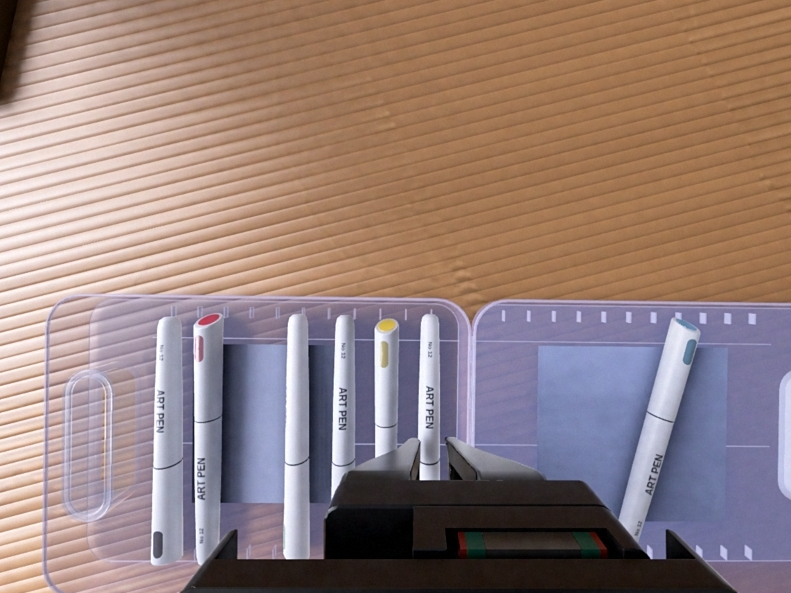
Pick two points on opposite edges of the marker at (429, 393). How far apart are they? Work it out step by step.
Real size ≈ 7.8 cm
Endpoints: (429, 314), (429, 464)
Size in the image = 464 - 314 = 150 px
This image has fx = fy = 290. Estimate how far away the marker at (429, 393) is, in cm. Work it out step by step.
Depth = focal length × real size / size in the image = 290 × 7.8 / 150 = 15.1 cm
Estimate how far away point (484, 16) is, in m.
0.167
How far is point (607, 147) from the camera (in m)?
0.168
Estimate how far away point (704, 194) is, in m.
0.169
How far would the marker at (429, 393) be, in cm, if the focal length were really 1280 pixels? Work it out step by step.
Depth = focal length × real size / size in the image = 1280 × 7.8 / 150 = 66.6 cm
